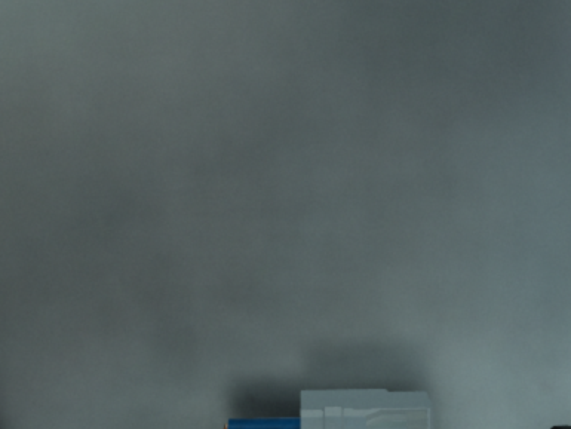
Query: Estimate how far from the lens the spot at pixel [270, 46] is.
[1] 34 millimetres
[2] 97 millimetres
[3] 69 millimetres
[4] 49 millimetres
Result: [2] 97 millimetres
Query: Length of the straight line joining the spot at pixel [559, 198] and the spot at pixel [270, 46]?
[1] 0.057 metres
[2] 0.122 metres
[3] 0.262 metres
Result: [1] 0.057 metres
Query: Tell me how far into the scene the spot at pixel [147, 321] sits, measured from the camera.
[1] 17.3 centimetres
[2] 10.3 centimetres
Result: [2] 10.3 centimetres
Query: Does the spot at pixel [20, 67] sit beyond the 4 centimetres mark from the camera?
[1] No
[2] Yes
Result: [2] Yes
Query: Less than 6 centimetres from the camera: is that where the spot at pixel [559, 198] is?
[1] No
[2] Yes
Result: [1] No
